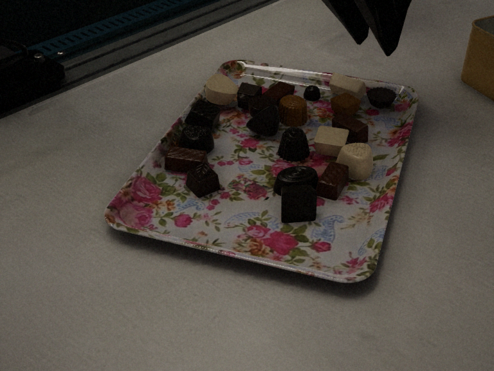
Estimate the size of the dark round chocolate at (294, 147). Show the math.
True size: about 3.0 cm
Edges: (291, 161), (300, 128)
Apparent size = sqrt((300 - 291)^2 + (161 - 128)^2) = 34 px
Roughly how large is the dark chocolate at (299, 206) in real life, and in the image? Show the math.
True size: about 2.9 cm
Edges: (299, 185), (299, 222)
Apparent size = 222 - 185 = 37 px
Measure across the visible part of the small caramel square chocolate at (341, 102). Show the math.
True size: about 2.8 cm
Edges: (330, 101), (359, 105)
Apparent size = sqrt((359 - 330)^2 + (105 - 101)^2) = 29 px
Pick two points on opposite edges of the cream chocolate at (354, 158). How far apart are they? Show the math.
True size: about 3.1 cm
Edges: (354, 142), (354, 178)
Apparent size = 178 - 142 = 36 px
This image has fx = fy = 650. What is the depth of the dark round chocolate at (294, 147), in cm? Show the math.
Distance from the camera = focal length * true size / apparent size = 650 * 3.0 / 34 = 57.4 cm
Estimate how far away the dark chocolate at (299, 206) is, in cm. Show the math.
Distance from the camera = focal length * true size / apparent size = 650 * 2.9 / 37 = 50.9 cm
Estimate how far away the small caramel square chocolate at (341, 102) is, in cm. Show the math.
Distance from the camera = focal length * true size / apparent size = 650 * 2.8 / 29 = 62.8 cm
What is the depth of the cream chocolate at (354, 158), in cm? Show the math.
Distance from the camera = focal length * true size / apparent size = 650 * 3.1 / 36 = 56.0 cm
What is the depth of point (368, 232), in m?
0.496
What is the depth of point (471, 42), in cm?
67.2
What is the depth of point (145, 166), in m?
0.554
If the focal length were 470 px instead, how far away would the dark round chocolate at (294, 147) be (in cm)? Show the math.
Distance from the camera = focal length * true size / apparent size = 470 * 3.0 / 34 = 41.5 cm
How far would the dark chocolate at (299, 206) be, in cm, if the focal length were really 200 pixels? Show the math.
Distance from the camera = focal length * true size / apparent size = 200 * 2.9 / 37 = 15.7 cm
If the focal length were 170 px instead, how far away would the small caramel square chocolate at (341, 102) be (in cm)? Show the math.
Distance from the camera = focal length * true size / apparent size = 170 * 2.8 / 29 = 16.4 cm
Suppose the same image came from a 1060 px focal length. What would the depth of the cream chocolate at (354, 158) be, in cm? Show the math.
Distance from the camera = focal length * true size / apparent size = 1060 * 3.1 / 36 = 91.3 cm
